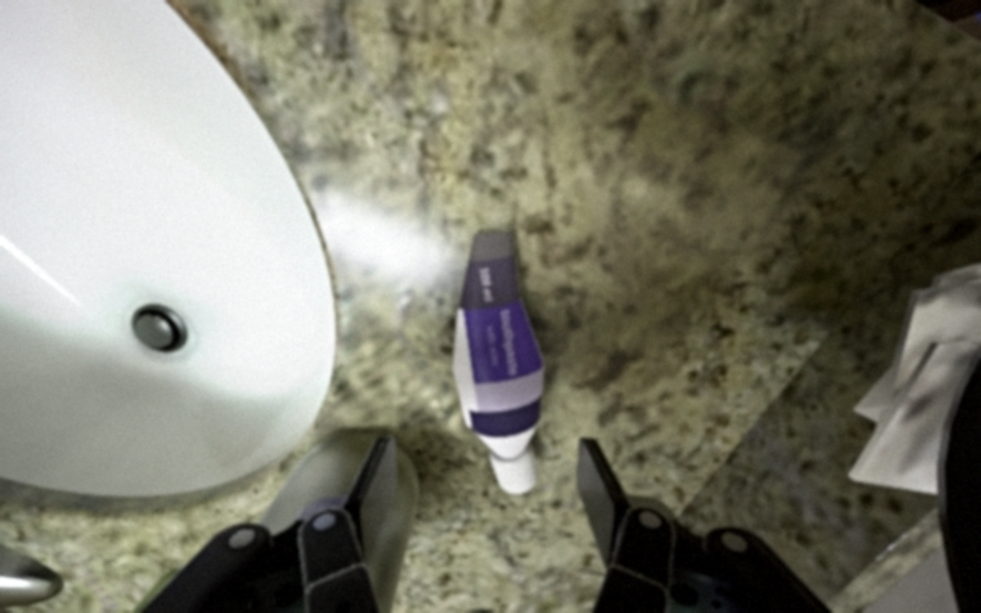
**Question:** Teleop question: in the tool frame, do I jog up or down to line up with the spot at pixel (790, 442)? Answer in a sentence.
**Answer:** In gripper coordinates, the vertical direction toward the spot at pixel (790, 442) is down.

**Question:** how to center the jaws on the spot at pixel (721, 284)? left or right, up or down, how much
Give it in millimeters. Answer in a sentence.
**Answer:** The offset is 115 mm to the right and 60 mm up.

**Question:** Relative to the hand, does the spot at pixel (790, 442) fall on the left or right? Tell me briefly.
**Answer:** From what I can see, right.

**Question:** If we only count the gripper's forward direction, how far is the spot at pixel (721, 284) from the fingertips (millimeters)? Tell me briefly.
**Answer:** 47 mm along the approach axis.

